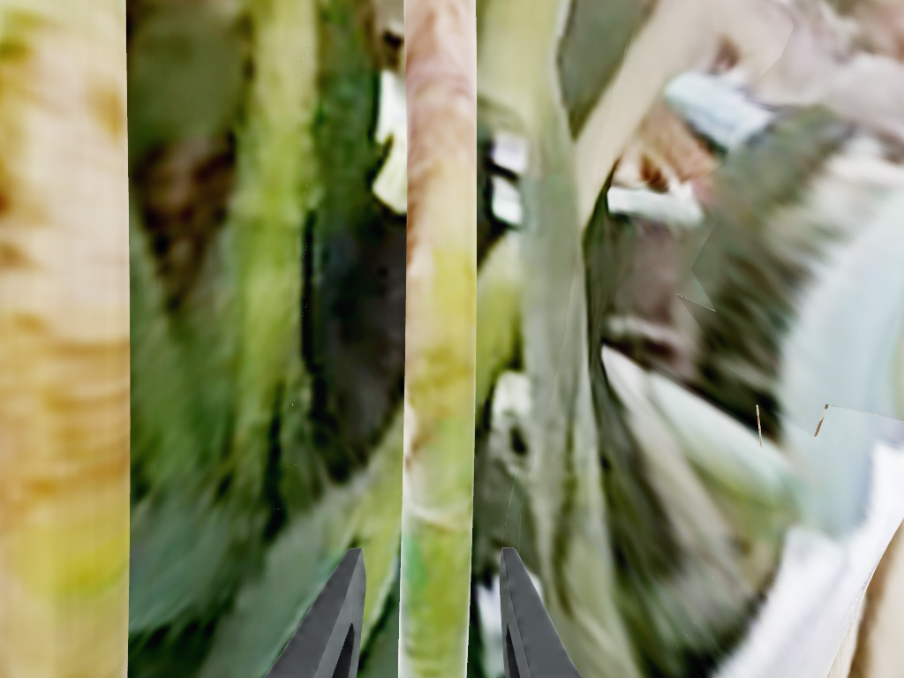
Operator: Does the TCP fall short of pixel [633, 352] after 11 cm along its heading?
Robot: no
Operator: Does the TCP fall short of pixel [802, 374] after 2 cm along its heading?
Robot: yes
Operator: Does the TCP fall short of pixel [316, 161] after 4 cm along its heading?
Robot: yes
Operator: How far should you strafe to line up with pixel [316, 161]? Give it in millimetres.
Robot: 34 mm left
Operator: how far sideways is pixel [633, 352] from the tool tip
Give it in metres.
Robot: 0.066 m right
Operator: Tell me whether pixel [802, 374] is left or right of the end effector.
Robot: right
